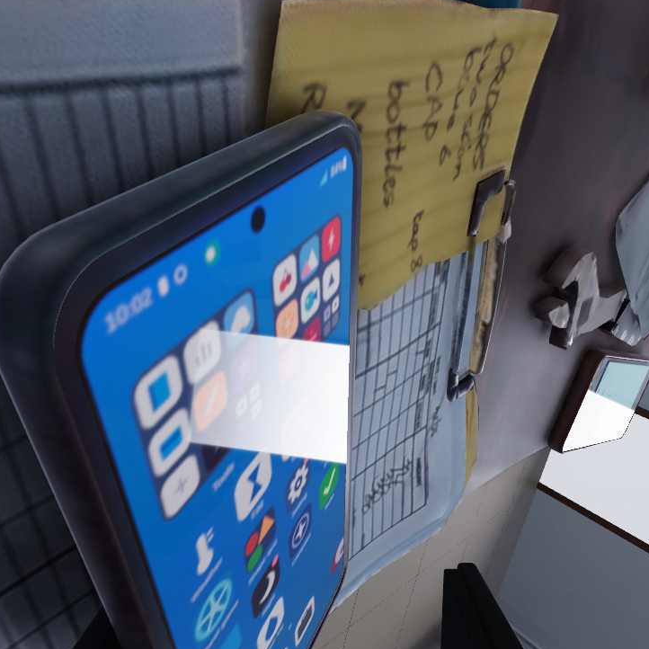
Report the depth value at point (219, 394). Answer in cm. Reply in plain English. -> That's 8.4 centimetres.
Need depth of the silver adjustable wrench at (578, 277) from the camera. Answer in cm. Reply in plain English. -> I'd estimate 27.1 centimetres.
The smartphone at (144, 306) is how far from the camera in cm? Reply in plain English. -> About 6.4 centimetres.
